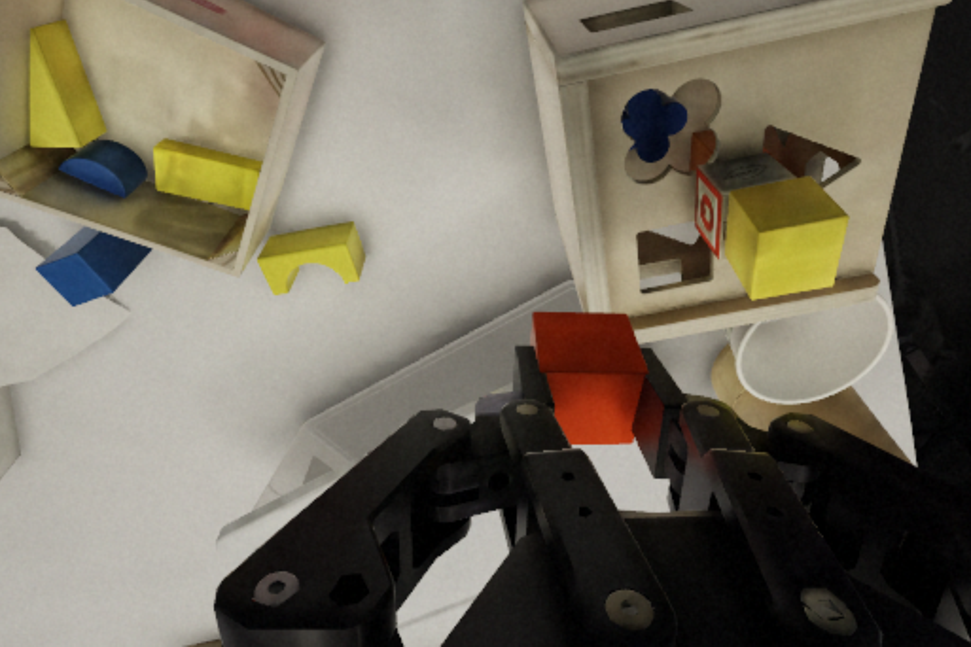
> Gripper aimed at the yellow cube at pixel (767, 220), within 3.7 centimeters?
No.
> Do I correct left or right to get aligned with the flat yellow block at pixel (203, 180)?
Left, as far as I can tell.
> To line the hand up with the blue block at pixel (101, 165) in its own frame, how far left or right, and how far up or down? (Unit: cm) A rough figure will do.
Aligning the claw with the blue block at pixel (101, 165) in the gripper's frame takes 25 centimeters left and 5 centimeters up.
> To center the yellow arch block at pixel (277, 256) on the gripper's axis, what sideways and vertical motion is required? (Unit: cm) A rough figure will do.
Move the gripper 16 centimeters left and 1 centimeter down.
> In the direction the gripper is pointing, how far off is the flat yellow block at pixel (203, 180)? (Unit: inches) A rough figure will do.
Approx. 8 inches.
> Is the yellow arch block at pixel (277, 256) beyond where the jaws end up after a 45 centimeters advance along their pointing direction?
No.
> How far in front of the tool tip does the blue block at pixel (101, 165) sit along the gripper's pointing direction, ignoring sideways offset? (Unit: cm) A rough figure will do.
Roughly 18 centimeters ahead of the tips.
